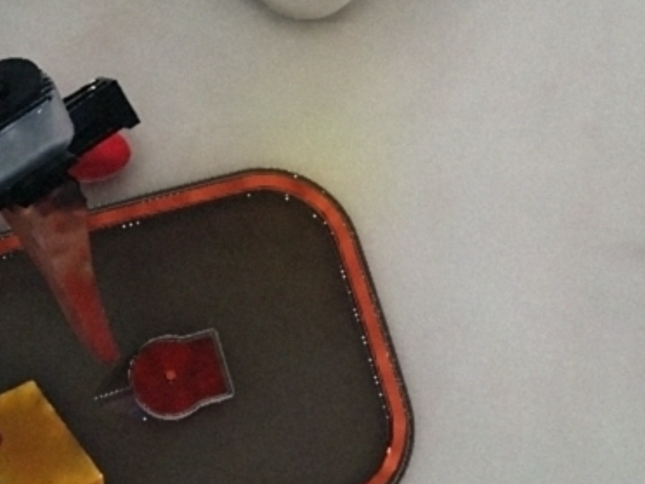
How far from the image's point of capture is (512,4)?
2.821 ft

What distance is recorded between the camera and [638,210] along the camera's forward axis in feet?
2.778

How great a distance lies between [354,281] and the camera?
0.795 m

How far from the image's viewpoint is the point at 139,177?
2.650ft

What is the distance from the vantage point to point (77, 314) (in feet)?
2.293

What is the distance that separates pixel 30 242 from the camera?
69.0cm

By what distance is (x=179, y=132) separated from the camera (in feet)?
2.677

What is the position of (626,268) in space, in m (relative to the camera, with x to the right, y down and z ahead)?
(0.135, 0.011, 0.839)

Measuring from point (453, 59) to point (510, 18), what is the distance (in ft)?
0.115

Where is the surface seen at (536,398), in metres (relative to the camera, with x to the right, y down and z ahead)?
(0.092, 0.067, 0.817)

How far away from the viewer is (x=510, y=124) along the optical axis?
84.5 centimetres

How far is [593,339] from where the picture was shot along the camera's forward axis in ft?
2.717

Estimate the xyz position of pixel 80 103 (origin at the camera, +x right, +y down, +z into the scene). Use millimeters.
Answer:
(-88, -51, 683)

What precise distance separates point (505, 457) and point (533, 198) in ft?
0.380
